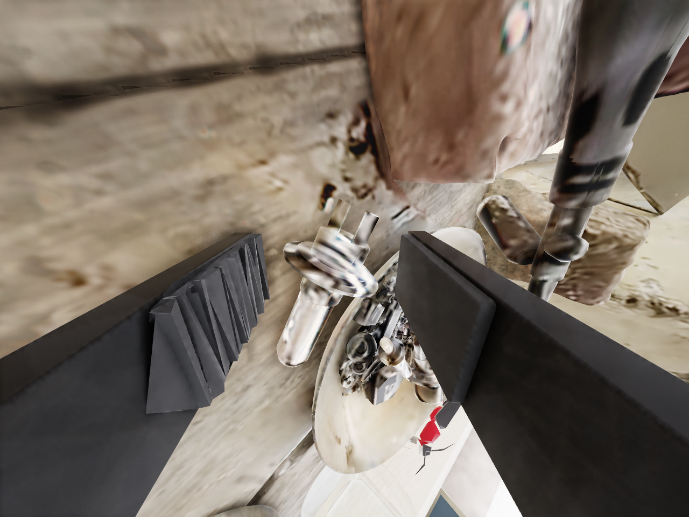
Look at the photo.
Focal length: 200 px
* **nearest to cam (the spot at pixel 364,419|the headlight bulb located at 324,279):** headlight bulb located at 324,279
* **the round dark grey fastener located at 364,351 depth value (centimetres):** 12.5
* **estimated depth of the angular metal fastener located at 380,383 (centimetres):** 14.3
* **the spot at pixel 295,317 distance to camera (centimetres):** 8.6
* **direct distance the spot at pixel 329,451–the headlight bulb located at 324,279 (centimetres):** 11.5
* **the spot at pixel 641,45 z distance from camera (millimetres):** 61
